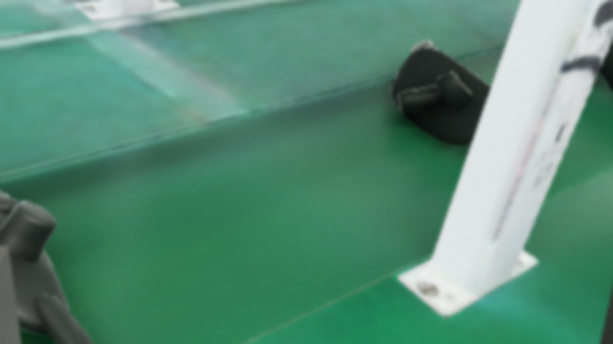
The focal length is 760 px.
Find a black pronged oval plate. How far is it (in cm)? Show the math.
Location: (445, 99)
Opposite edges: (419, 127), (463, 66)
Apparent span = sqrt((463 - 419)**2 + (127 - 66)**2) = 75 px
Real span ~ 6.7 cm
Depth = focal length * real span / apparent span = 760 * 6.7 / 75 = 67.9 cm
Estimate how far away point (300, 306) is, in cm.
48.1
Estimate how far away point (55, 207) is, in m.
0.531
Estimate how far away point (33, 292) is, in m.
0.420
